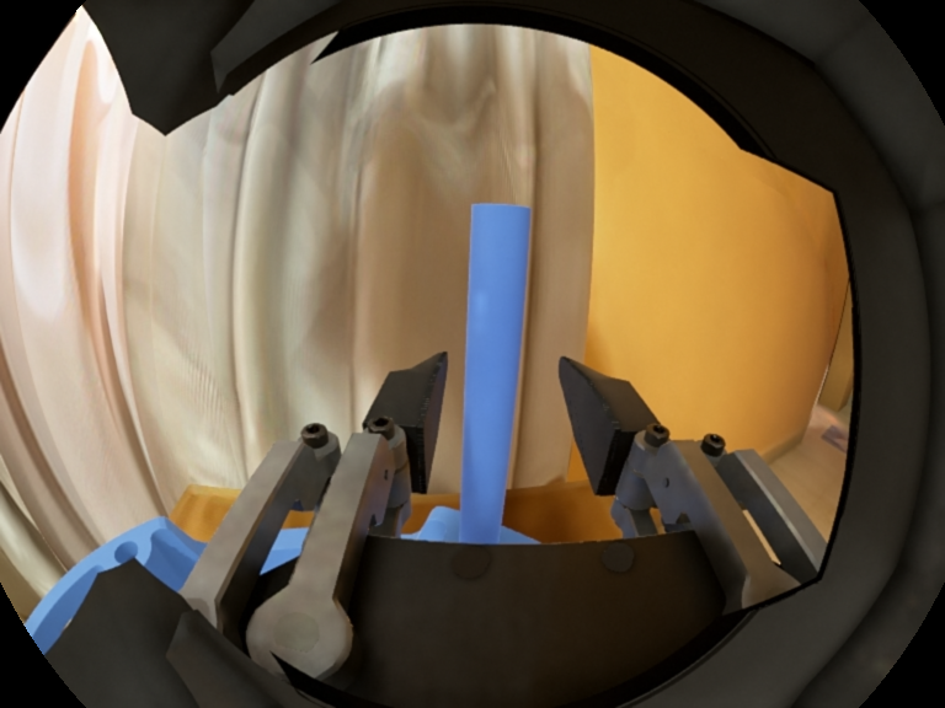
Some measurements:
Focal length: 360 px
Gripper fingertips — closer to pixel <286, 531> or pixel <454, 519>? Pixel <454, 519>.
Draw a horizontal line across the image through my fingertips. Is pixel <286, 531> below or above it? Below.
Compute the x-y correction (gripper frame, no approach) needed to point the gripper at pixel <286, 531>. 14.2 centimeters to the left, then 14.0 centimeters down.
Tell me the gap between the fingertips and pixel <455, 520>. 11.2 centimeters.
